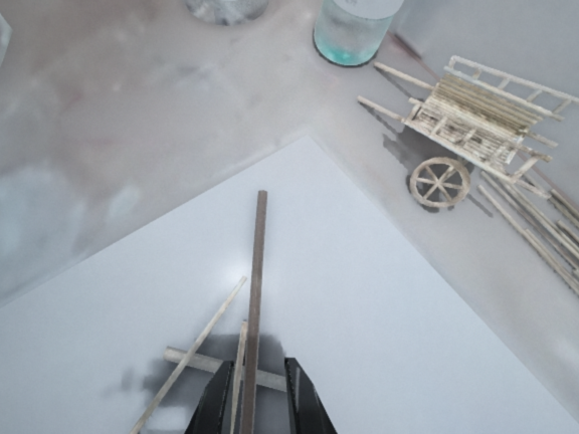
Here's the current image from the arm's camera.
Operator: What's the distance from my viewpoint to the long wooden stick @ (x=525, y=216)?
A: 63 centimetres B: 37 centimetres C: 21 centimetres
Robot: C
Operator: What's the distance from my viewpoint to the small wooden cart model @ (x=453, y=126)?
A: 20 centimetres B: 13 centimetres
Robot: A
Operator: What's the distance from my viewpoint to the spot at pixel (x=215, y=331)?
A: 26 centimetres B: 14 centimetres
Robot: B
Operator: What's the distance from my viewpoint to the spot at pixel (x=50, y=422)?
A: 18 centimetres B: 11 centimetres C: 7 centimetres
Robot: B
